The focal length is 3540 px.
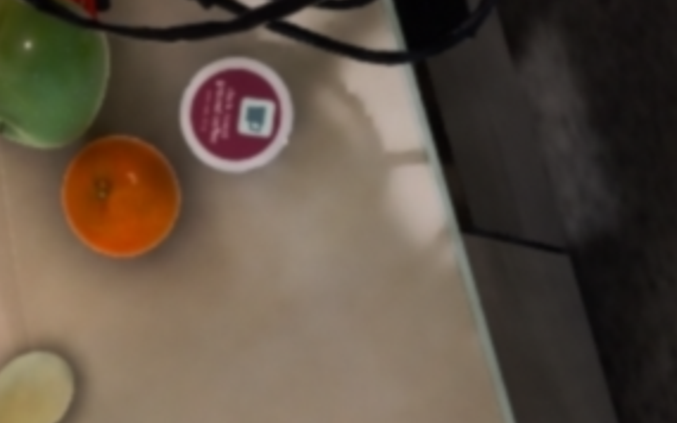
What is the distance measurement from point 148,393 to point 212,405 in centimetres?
3.0

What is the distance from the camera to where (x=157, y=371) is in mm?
1598

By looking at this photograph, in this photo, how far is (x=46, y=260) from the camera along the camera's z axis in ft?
5.27

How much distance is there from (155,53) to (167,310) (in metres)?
0.12

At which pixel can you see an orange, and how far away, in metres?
[122,179], 1.557 metres

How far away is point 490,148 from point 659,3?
43.1cm

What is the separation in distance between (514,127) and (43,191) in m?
0.71

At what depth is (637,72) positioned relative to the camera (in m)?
2.43

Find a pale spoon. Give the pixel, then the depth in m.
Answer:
(48,390), 1.601 m

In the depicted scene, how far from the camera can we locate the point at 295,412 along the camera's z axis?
1.59m

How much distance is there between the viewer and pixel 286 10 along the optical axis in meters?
1.34

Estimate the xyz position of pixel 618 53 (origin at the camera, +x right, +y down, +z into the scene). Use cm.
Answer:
(19.2, -10.9, 243.3)

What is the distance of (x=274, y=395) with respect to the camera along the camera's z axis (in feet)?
5.22

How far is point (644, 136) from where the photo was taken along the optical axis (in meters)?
2.43

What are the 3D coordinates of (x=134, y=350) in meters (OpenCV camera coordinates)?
(-0.092, 0.063, 1.599)

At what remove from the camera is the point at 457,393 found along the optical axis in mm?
1578

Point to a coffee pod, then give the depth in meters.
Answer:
(214, 120), 1.551 meters
